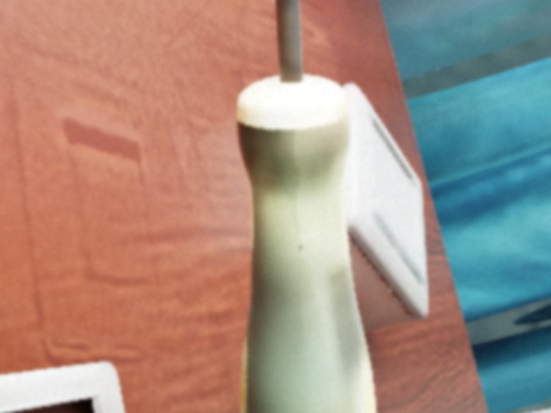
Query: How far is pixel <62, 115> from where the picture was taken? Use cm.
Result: About 37.3 cm.
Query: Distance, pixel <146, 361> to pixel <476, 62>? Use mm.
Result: About 1300 mm.
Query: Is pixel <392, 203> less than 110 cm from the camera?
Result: Yes.
